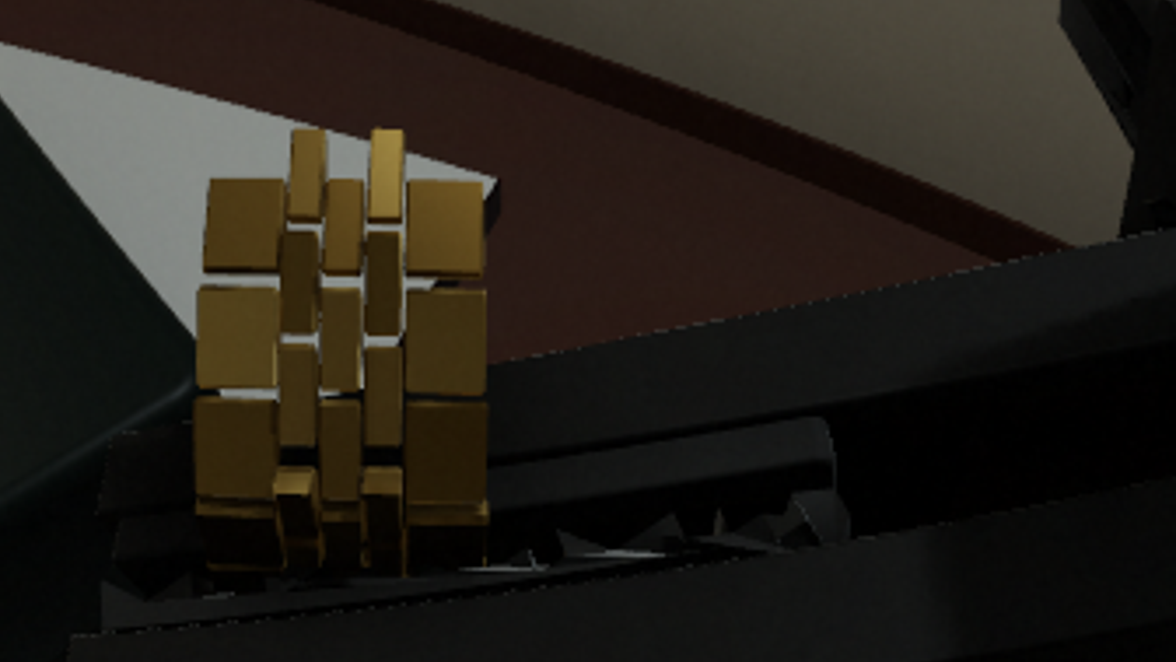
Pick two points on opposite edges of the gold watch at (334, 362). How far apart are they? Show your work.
Physical size ≈ 1.5 cm
Edges: (196, 362), (485, 362)
Size in the image = 485 - 196 = 289 px
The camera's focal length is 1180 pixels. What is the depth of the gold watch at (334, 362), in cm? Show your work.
Depth = focal length · physical size / size in the image = 1180 · 1.5 / 289 = 6.1 cm
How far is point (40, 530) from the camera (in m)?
0.379
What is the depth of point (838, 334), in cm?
6.8
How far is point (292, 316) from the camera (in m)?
0.062
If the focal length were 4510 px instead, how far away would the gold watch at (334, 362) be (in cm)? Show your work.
Depth = focal length · physical size / size in the image = 4510 · 1.5 / 289 = 23.4 cm
